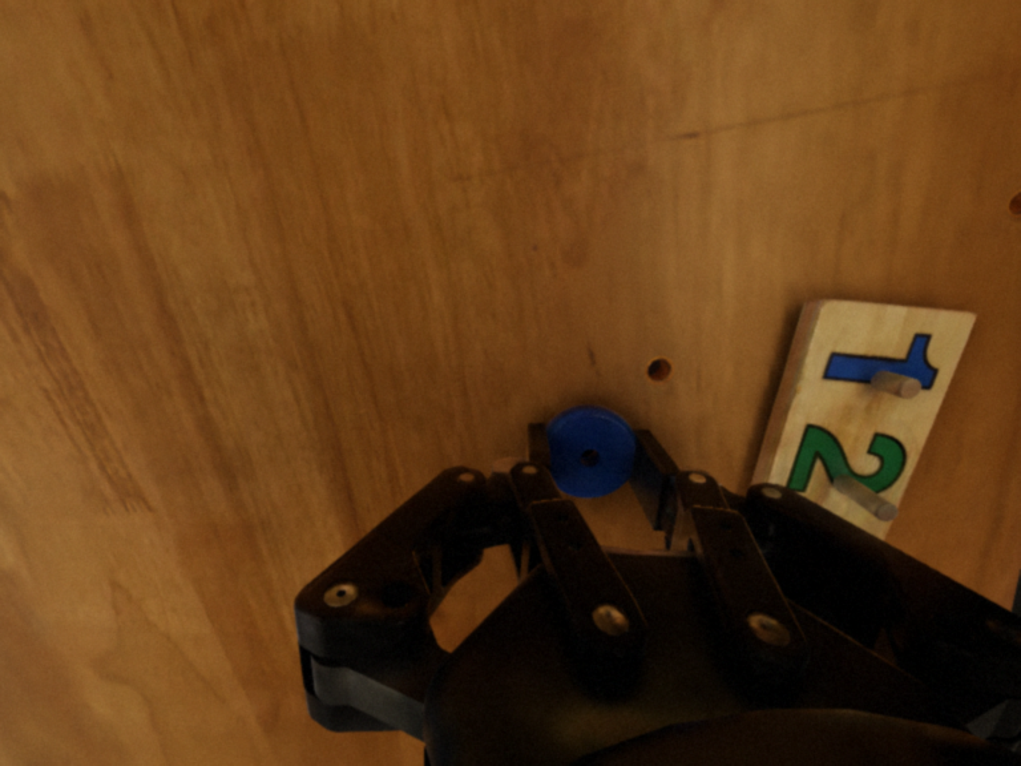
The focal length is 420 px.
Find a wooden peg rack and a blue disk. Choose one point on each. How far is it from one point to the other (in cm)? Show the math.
Wooden peg rack: pixel (850, 361), depth ≈ 14.7 cm
Blue disk: pixel (605, 428), depth ≈ 15.6 cm
Gap across the image ≈ 8.8 cm
Depth gap = 15.6 - 14.7 = 0.9 cm
Straight-line distance = √(gap across the image² + depth gap²) = √(8.8² + 0.9²) = 8.8 cm
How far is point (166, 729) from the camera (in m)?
0.223
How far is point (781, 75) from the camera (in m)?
0.133
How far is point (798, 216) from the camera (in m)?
0.145
